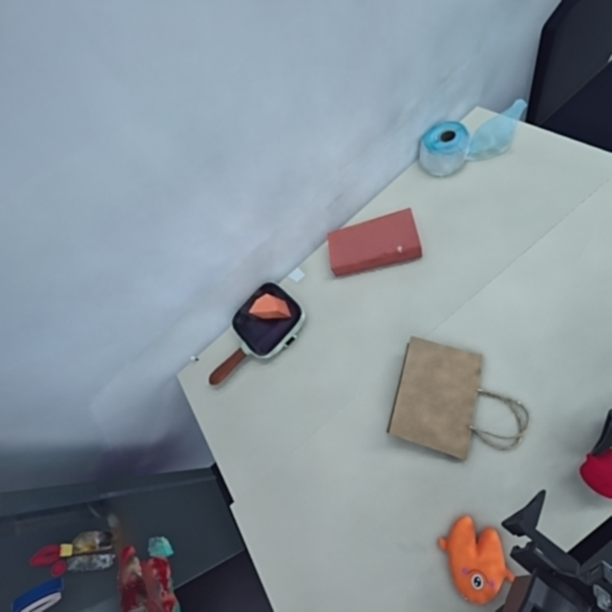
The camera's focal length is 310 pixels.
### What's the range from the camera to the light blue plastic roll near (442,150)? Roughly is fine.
Approx. 32 inches.

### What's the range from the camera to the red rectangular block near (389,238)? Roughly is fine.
Approx. 31 inches.

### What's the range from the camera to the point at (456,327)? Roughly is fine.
Approx. 27 inches.

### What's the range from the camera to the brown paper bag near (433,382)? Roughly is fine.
Approx. 24 inches.

